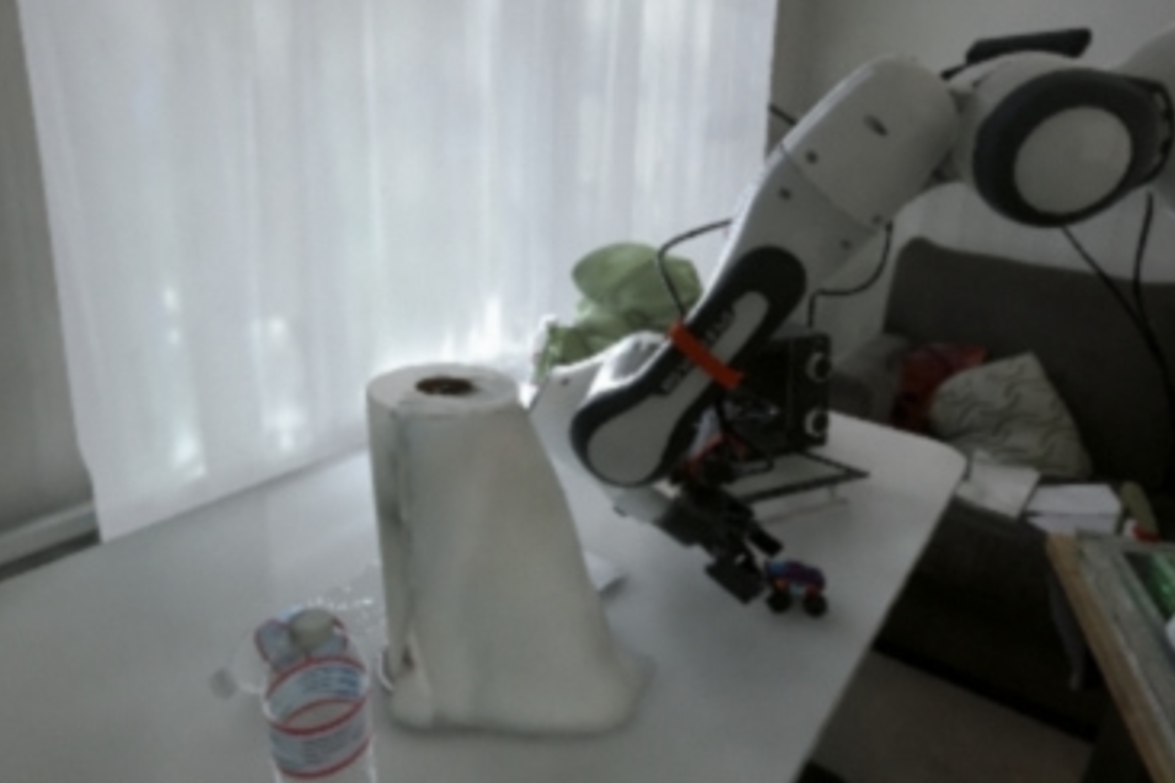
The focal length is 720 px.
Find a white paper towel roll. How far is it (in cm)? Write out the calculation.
Pixel: (505, 537)
Opposite edges: (499, 373), (526, 731)
Size in pixels = sqrt((526 - 499)^2 + (731 - 373)^2) = 359 px
Actual size: about 31.2 cm
Depth = focal length * actual size / size in pixels = 720 * 31.2 / 359 = 62.6 cm
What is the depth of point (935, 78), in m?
0.533
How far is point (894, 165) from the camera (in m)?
0.537
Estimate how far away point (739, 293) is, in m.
0.562
